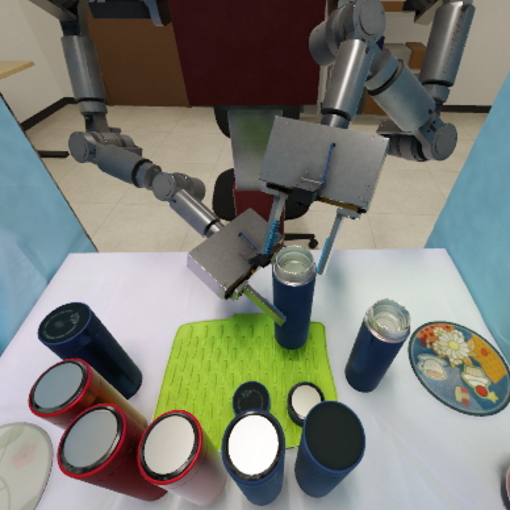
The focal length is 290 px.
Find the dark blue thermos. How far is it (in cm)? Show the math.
Location: (292, 284)
Opposite edges: (273, 297), (312, 297)
Apparent size = 312 − 273 = 39 px
True size ≈ 5.7 cm
Distance = focal length × true size / apparent size = 290 × 5.7 / 39 = 42.4 cm
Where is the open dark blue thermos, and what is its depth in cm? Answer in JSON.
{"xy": [377, 339], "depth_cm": 40.4}
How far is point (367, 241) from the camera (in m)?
1.864
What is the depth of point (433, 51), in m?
0.495
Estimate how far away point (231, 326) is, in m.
0.621
